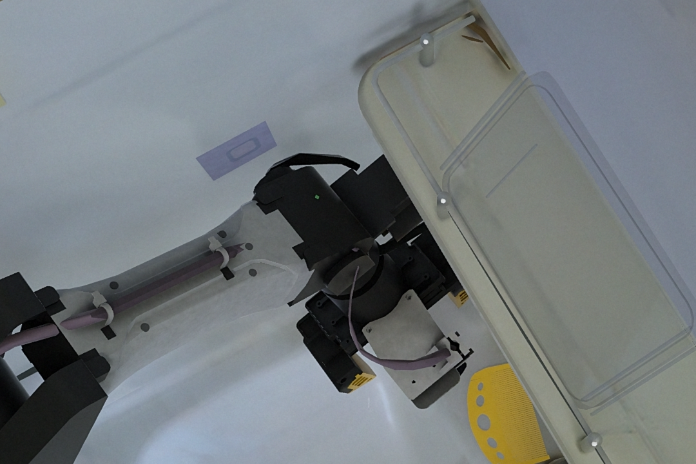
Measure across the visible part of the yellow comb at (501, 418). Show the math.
Real size ≈ 5.5 cm
Edges: (471, 428), (533, 408)
Size in pixels = √((533 − 471)² + (428 − 408)²) = 65 px
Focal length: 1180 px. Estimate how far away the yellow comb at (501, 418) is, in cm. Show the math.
Distance from the camera = focal length × real size ÷ size in pixels = 1180 × 5.5 ÷ 65 = 99.8 cm
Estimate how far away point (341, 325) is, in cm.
94.6
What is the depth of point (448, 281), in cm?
93.9
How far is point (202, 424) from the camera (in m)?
1.05
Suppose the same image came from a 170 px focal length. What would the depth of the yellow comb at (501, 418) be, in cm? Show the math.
Distance from the camera = focal length × real size ÷ size in pixels = 170 × 5.5 ÷ 65 = 14.4 cm
